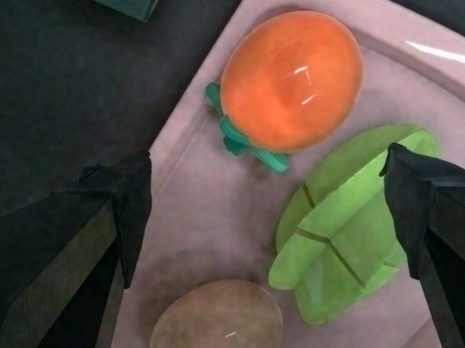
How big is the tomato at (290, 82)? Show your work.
Real span ≈ 4.8 cm
Opposite edges: (224, 133), (353, 35)
Span in the image = √((353 − 224)² + (133 − 35)²) = 162 px
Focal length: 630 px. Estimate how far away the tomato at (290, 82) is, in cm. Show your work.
Distance from the camera = focal length × real span / span in the image = 630 × 4.8 / 162 = 18.7 cm
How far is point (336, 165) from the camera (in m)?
0.224
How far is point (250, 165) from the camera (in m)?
0.235
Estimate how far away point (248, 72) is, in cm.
18.5
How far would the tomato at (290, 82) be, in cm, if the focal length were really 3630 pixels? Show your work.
Distance from the camera = focal length × real span / span in the image = 3630 × 4.8 / 162 = 107.6 cm
